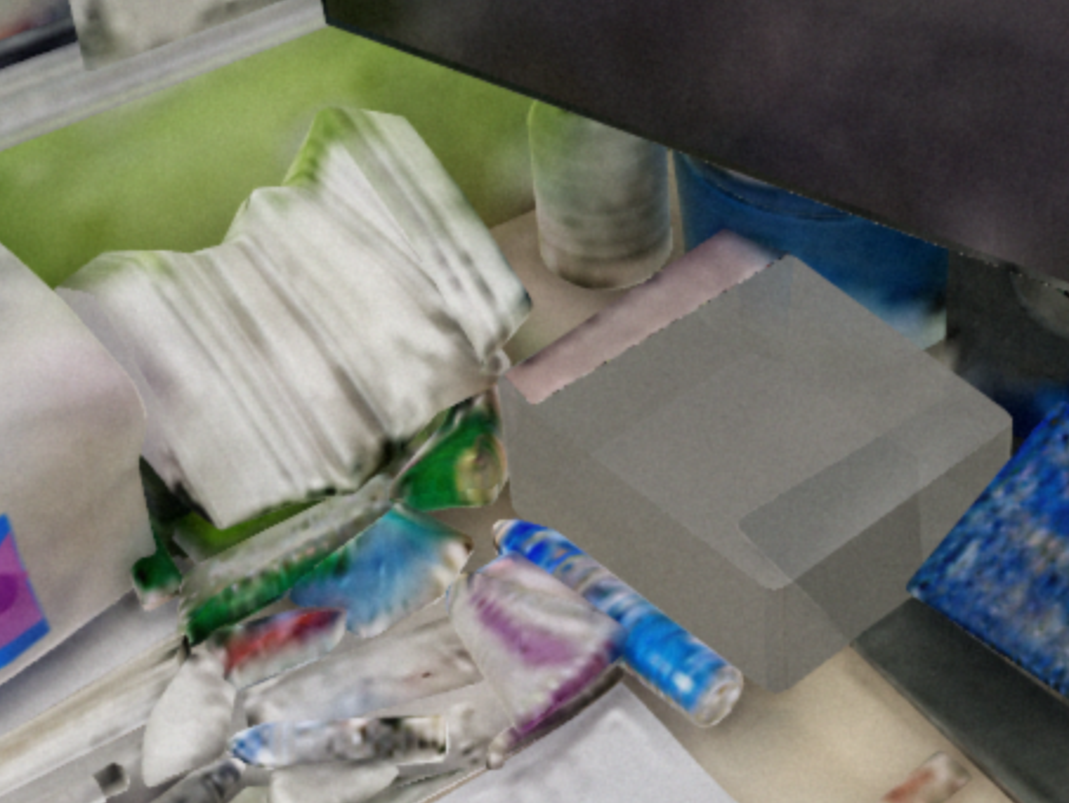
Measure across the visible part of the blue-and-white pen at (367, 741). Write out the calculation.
Actual span ≈ 7.5 cm
Endpoints: (226, 747), (447, 738)
Apparent span = sqrt((447 - 226)^2 + (747 - 738)^2) = 221 px
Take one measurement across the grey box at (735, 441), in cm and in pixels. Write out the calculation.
Actual span ≈ 15.7 cm
Endpoints: (575, 328), (917, 570)
Apparent span = sqrt((917 - 575)^2 + (570 - 328)^2) = 419 px
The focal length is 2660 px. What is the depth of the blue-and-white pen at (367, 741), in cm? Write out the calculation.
Depth = focal length * actual span / apparent span = 2660 * 7.5 / 221 = 90.3 cm
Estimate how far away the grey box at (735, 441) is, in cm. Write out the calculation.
Depth = focal length * actual span / apparent span = 2660 * 15.7 / 419 = 99.7 cm
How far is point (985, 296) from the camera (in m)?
1.00
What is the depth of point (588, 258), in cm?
109.3
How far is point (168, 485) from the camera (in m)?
0.96
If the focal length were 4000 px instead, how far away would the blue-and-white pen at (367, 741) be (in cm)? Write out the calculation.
Depth = focal length * actual span / apparent span = 4000 * 7.5 / 221 = 135.7 cm
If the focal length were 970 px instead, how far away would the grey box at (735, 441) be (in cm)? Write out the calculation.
Depth = focal length * actual span / apparent span = 970 * 15.7 / 419 = 36.3 cm
